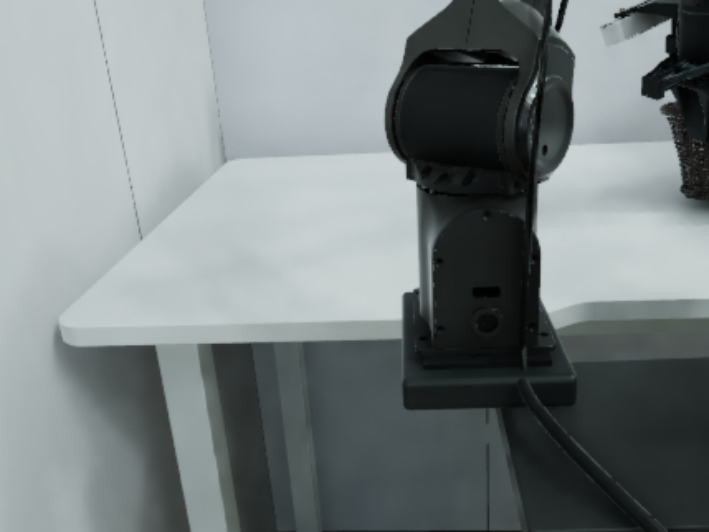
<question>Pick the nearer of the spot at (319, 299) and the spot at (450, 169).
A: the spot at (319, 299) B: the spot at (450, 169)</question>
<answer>B</answer>
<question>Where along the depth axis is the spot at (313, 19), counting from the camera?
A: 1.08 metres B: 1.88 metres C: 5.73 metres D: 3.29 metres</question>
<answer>A</answer>
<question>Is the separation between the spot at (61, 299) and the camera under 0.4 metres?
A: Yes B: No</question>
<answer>B</answer>
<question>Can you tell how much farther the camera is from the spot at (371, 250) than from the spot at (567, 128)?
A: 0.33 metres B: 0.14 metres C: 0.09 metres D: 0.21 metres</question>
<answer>A</answer>
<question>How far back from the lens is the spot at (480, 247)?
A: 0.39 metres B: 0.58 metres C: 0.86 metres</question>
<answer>A</answer>
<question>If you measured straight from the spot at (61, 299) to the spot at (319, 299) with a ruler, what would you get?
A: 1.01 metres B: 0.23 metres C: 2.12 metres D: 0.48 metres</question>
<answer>B</answer>
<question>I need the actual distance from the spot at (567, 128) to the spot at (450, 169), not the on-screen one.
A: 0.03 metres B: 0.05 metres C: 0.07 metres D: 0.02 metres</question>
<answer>C</answer>
